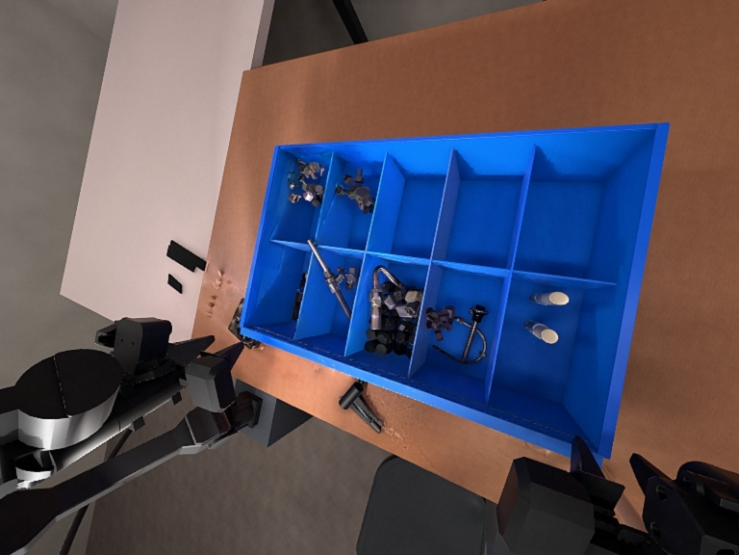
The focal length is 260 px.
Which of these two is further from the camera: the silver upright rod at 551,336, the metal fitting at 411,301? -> The metal fitting lies farther out.
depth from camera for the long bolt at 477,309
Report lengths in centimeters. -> The depth is 41.8 centimetres.
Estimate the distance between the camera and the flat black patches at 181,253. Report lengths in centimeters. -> I'd say 79.2 centimetres.
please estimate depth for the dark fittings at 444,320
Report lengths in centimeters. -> Estimated at 39.4 centimetres.
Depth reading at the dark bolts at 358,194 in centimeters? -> It's roughly 43.5 centimetres from the lens.
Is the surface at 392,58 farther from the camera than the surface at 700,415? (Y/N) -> Y.
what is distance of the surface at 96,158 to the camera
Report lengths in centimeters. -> I'd estimate 110.1 centimetres.
